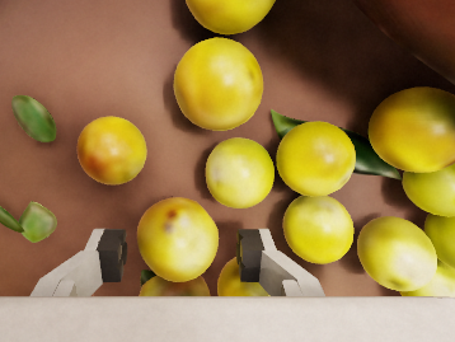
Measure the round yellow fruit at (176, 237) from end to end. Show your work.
True size ≈ 3.9 cm
Endpoints: (148, 209), (207, 268)
Size in the image = √((207 − 148)² + (268 − 209)²) = 83 px
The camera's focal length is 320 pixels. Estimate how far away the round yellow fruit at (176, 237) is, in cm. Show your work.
Distance from the camera = focal length × true size / size in the image = 320 × 3.9 / 83 = 15.0 cm
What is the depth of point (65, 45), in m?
0.153
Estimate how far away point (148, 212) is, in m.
0.153
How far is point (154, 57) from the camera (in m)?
0.153
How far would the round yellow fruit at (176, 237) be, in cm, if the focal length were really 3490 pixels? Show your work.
Distance from the camera = focal length × true size / size in the image = 3490 × 3.9 / 83 = 164.0 cm
